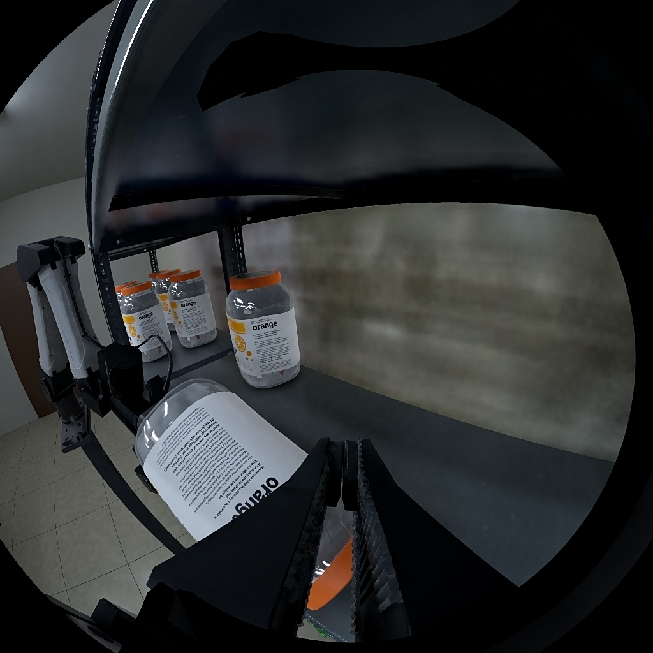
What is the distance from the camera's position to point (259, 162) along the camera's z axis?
0.196m

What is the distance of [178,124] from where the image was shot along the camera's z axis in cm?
9.2

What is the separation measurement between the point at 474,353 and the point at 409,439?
0.443 m

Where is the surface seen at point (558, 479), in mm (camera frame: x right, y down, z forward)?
(335, 220, 238)

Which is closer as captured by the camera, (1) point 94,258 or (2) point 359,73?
(2) point 359,73

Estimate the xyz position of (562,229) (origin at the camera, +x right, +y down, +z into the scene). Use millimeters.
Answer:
(557, -229, 429)

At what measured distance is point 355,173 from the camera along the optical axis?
276 millimetres

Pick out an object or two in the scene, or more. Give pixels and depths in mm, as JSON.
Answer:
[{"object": "grey slotted rack post", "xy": [91, 137], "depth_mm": 315}, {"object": "orange lid jar", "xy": [256, 295], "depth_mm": 494}]

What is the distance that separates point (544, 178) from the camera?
194 millimetres

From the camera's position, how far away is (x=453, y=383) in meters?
0.773

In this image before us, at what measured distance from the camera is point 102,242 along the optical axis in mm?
415

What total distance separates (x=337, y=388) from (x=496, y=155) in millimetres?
487

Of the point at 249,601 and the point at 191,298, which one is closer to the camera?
the point at 249,601

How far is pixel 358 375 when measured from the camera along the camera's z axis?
1055 mm

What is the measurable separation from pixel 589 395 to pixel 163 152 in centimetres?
93.4

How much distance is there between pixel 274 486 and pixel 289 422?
29.2 centimetres

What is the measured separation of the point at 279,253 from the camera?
3.789ft

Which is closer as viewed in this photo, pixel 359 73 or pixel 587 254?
pixel 359 73
